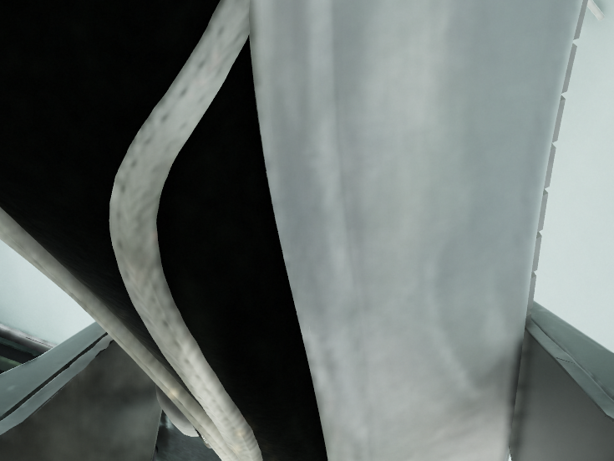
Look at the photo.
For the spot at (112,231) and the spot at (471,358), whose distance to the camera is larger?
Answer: the spot at (471,358)
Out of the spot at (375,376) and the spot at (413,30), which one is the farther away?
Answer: the spot at (375,376)
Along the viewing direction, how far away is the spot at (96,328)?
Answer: 12.3 centimetres
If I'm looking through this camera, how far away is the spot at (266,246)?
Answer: 9.3 centimetres
